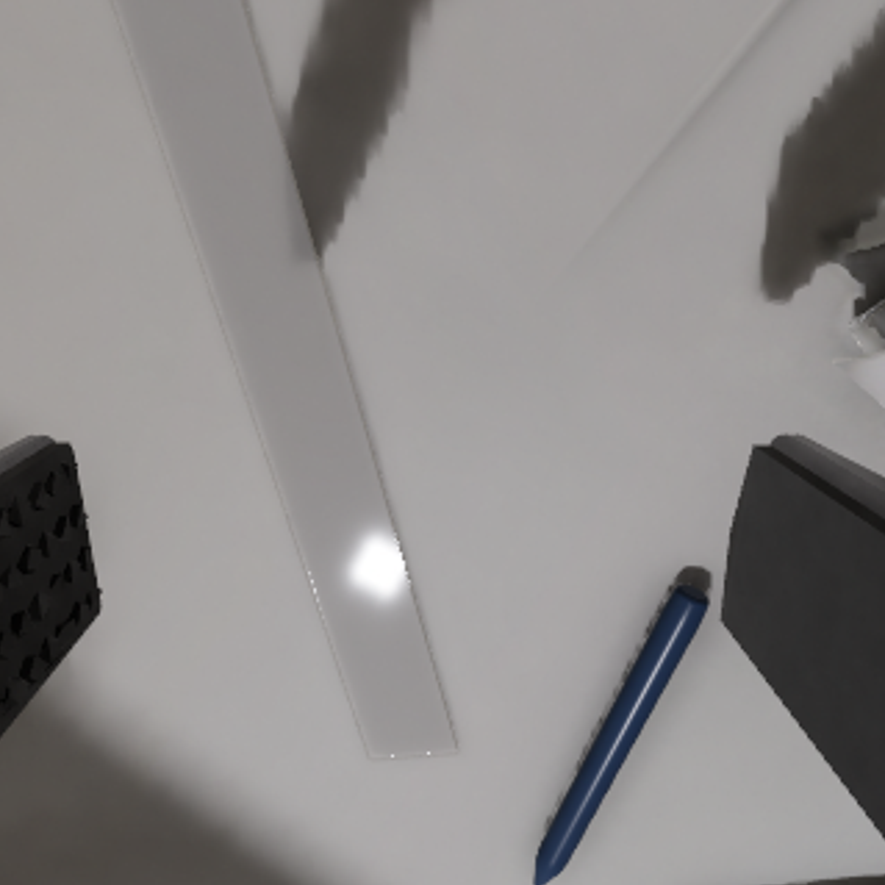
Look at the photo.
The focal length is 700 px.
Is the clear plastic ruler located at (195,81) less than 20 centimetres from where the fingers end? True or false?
true
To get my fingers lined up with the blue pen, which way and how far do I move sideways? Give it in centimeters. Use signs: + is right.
5.5
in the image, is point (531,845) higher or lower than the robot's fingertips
lower
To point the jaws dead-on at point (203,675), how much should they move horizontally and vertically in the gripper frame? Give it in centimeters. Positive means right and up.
[-5.5, -8.0]
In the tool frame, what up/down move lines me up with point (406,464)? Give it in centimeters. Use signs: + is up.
-1.4
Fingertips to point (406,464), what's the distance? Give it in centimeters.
6.8
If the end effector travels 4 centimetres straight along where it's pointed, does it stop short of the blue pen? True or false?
true
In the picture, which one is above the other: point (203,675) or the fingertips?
the fingertips
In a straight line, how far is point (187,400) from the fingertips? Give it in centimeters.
9.0
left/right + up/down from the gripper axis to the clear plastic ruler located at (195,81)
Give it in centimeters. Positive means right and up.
[-4.2, 6.2]
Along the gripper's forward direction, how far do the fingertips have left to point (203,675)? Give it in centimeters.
7.6
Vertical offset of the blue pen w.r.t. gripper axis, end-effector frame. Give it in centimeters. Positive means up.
-6.0
